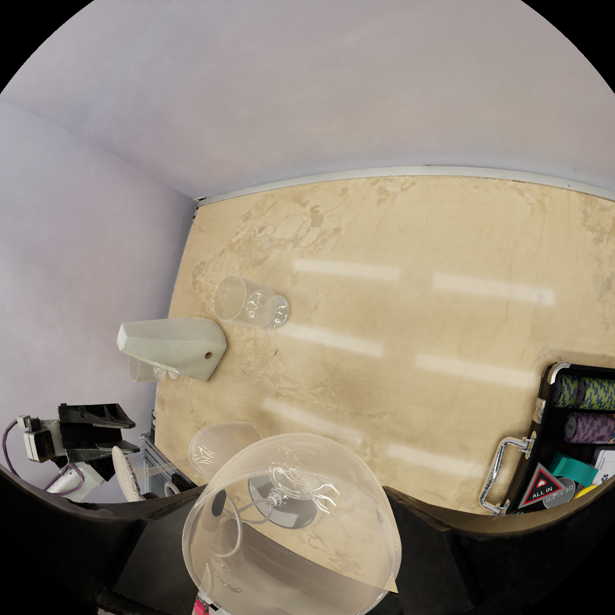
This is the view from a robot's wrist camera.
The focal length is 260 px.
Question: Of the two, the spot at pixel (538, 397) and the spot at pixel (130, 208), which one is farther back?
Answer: spot at pixel (130, 208)

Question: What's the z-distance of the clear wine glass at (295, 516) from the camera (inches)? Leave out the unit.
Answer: 4.6

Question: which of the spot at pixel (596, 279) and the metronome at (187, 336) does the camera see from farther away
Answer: metronome at (187, 336)

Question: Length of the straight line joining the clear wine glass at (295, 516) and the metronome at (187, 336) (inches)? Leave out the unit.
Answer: 14.7

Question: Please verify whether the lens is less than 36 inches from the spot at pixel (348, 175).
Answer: yes

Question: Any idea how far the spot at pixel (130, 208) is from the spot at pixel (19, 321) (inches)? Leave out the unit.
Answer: 15.8

